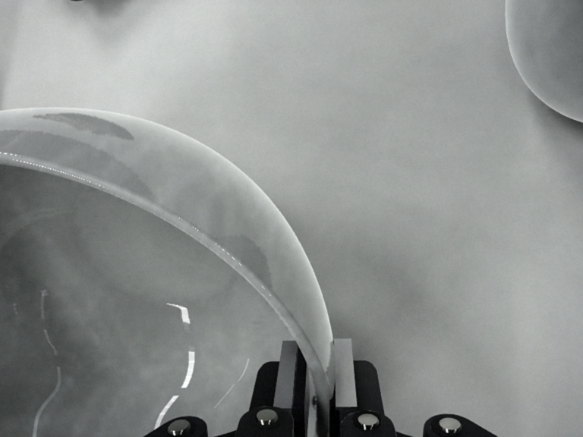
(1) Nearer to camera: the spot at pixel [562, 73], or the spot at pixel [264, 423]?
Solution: The spot at pixel [264, 423]
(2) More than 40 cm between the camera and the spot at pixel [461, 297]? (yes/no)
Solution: No
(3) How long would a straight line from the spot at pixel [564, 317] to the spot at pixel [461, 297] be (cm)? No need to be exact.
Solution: 4 cm
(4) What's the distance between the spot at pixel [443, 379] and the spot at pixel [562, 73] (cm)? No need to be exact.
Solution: 12 cm
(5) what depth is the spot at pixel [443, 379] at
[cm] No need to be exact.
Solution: 23 cm
